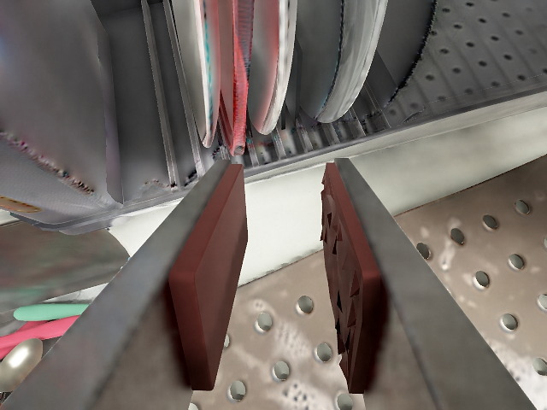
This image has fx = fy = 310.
1. Lateral shift needed to align the end effector with the white saucer seen at 197,16?
left 3.0 cm
2. Based on this wrist cam shot, is point 203,76 left of where the TCP is now? Yes or no?
yes
3. Is point 409,90 leftward or rightward of the gripper?
right
4. How far into the scene is point 203,76, counting from the camera?
12.1 cm
5. What distance along the pointing axis separates the jaws from the white saucer seen at 197,16?
4.9 cm
6. Is the gripper's aim off point 298,47 by no more than 1.5 cm? Yes or no?
no
